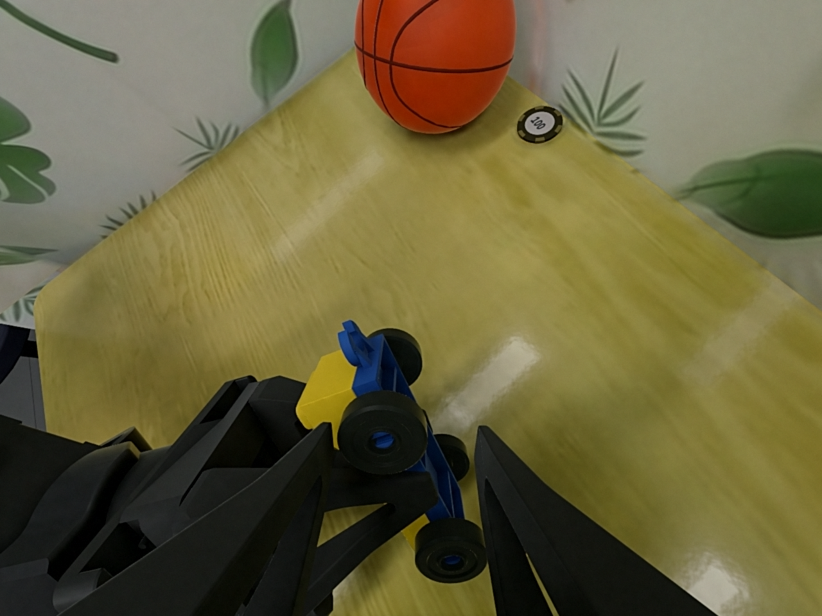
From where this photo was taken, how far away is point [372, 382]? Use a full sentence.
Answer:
Along the camera's viewing axis, point [372, 382] is 105 millimetres out.
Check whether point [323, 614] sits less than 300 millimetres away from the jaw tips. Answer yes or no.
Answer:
Yes.
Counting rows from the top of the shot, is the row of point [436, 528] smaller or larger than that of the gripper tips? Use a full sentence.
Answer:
The row number is larger for point [436, 528].
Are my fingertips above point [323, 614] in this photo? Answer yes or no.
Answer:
Yes.
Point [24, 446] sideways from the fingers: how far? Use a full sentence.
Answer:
The TCP must translate sideways to align with point [24, 446], by 179 millimetres to the left.
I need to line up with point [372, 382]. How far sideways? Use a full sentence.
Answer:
The horizontal offset in the image from the tool tip to point [372, 382] is 10 millimetres to the left.
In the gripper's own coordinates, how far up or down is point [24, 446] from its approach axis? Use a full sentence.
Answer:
The up/down offset of point [24, 446] from the tool axis, in the gripper's own frame, is 42 millimetres down.
